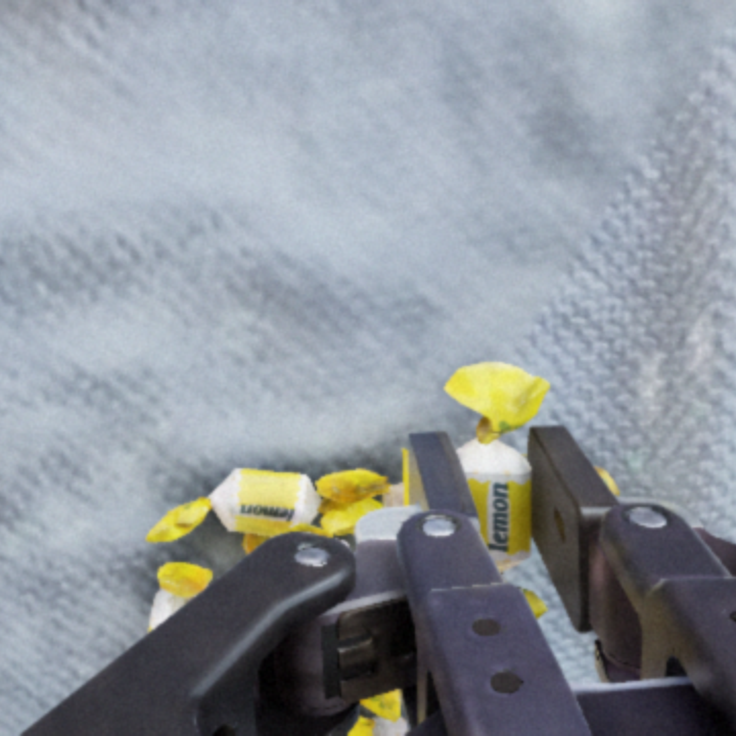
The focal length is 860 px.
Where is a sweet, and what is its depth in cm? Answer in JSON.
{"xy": [362, 481], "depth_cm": 20.6}
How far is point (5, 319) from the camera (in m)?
0.205
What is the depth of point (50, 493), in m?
0.220
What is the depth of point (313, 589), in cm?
10.8
